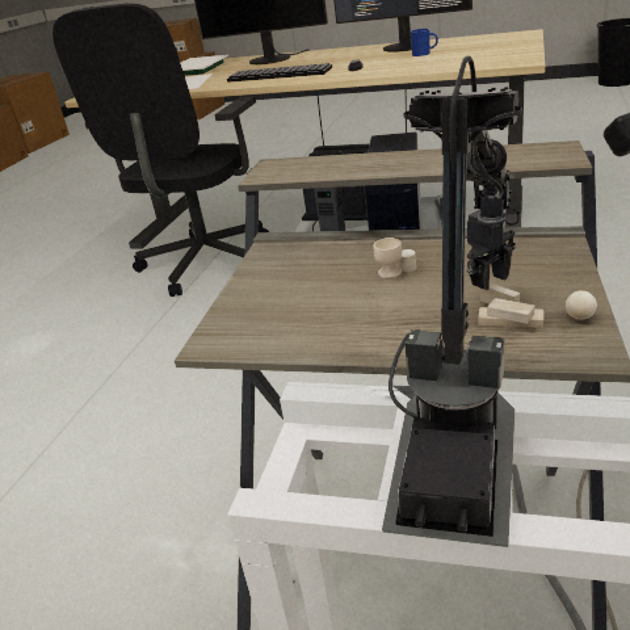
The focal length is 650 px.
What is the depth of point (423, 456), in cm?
67.7
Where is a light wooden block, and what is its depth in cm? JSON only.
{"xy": [538, 320], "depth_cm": 92.1}
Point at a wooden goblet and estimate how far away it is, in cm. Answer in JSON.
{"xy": [385, 247], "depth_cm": 111.9}
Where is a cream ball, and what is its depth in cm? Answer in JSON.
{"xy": [587, 306], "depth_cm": 90.5}
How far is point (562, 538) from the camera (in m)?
0.628
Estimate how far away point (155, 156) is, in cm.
250.8
